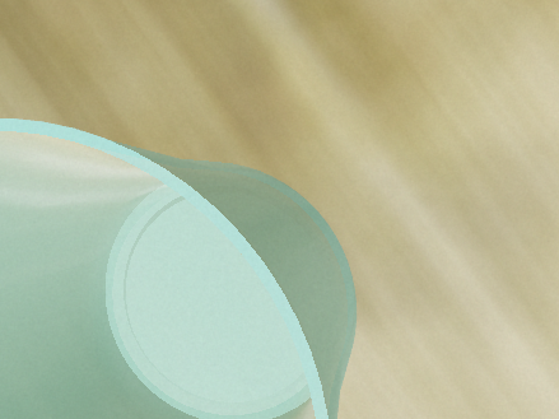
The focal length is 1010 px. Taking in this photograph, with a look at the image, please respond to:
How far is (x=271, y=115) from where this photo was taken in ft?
0.65

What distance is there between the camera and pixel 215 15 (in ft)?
0.65

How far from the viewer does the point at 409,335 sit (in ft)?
0.64

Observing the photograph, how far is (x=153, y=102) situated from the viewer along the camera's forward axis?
0.20 meters

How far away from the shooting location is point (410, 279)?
0.637ft

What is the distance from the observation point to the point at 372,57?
190 millimetres

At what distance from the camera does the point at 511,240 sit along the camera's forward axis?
0.19 meters

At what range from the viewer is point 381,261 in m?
0.20
